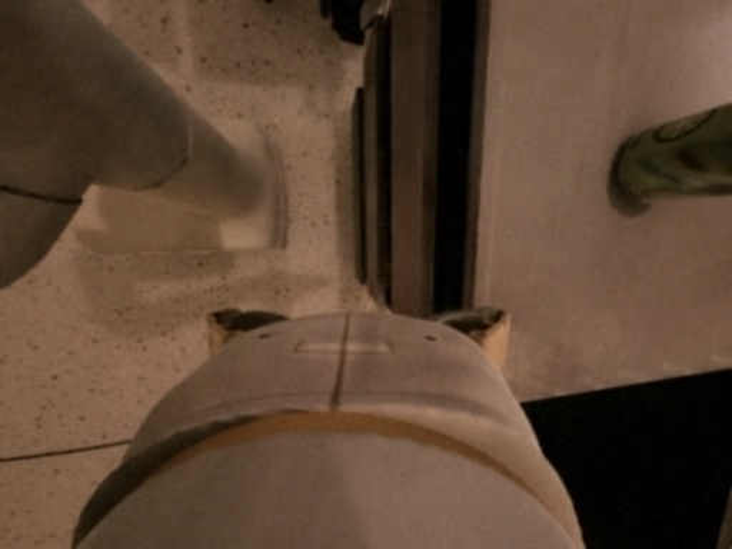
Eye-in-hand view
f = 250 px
Which object, the green can at (698, 173) or the spot at (659, 493), has more distance to the camera?

spot at (659, 493)

What is the depth value of the spot at (709, 180) (inches)?

7.0

Give me the range from the camera to the spot at (485, 346). [inches]

3.8

